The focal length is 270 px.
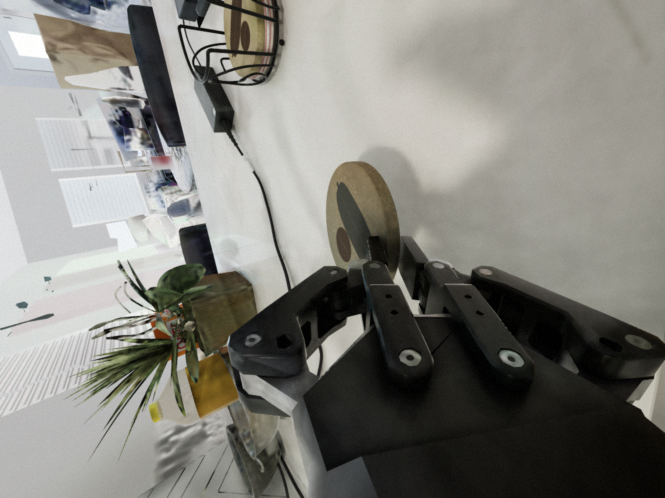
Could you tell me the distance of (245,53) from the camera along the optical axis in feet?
0.962

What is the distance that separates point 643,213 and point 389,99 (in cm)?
17.2

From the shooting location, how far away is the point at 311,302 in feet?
0.333

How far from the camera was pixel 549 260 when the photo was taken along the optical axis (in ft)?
0.533

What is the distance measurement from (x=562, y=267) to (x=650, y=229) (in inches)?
1.56

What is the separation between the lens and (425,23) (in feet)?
0.602

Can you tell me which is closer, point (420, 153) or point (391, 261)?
point (391, 261)

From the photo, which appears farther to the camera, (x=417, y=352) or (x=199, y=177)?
(x=199, y=177)

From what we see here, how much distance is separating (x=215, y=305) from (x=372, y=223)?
0.517 m

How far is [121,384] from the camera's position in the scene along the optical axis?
52.5 centimetres

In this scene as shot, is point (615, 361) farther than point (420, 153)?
No

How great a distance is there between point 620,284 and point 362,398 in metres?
0.161

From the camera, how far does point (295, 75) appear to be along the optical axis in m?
0.309

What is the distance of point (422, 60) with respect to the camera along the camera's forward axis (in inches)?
7.53

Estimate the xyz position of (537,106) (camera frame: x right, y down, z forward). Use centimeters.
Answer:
(11.2, -7.8, 14.8)

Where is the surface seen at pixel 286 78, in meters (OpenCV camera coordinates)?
(-0.055, -0.204, 0.324)

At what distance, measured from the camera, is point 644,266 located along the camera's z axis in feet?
0.434
